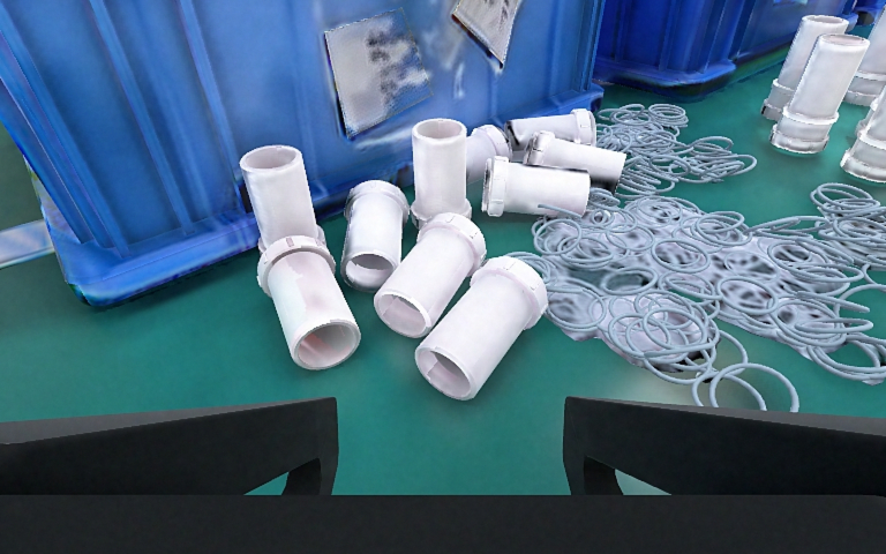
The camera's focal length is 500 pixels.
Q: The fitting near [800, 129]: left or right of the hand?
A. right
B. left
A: A. right
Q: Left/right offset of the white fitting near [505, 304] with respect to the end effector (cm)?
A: 2.0 centimetres to the right
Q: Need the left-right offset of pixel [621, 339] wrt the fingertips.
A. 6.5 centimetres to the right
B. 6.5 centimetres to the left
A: A. 6.5 centimetres to the right
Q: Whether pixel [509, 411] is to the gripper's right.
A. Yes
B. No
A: A. Yes
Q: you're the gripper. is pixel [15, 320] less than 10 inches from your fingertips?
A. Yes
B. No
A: A. Yes
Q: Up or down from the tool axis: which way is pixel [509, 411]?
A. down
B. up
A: A. down
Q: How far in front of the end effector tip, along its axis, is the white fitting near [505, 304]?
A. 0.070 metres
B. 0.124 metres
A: A. 0.070 metres
